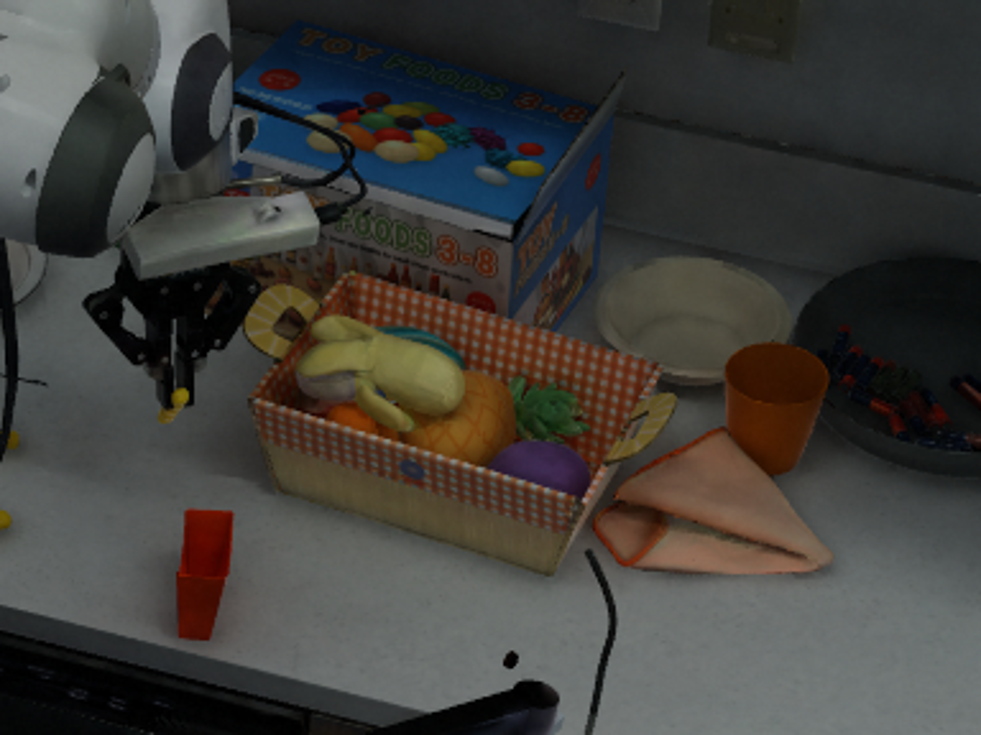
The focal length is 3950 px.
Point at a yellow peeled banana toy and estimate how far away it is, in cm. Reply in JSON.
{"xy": [343, 350], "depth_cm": 291.7}
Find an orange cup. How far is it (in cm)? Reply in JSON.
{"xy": [777, 432], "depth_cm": 299.6}
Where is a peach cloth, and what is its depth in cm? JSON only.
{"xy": [719, 496], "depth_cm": 298.0}
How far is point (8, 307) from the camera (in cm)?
260.2
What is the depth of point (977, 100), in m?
3.130
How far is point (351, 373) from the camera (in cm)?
291.4
